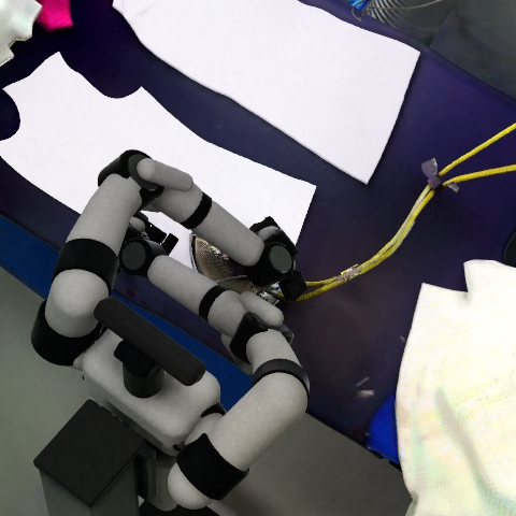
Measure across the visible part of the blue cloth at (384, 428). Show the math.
Real size ≈ 5.7 cm
Edge pixels: (365, 430), (397, 427)
Apparent size = √((397 − 365)² + (430 − 427)²) = 32 px
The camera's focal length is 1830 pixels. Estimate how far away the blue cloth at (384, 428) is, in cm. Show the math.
Distance = focal length × real size ÷ apparent size = 1830 × 5.7 ÷ 32 = 326.0 cm
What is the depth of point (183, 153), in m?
3.420
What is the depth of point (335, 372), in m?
3.280
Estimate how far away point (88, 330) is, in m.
2.703
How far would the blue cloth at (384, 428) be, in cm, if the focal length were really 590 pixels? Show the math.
Distance = focal length × real size ÷ apparent size = 590 × 5.7 ÷ 32 = 105.1 cm
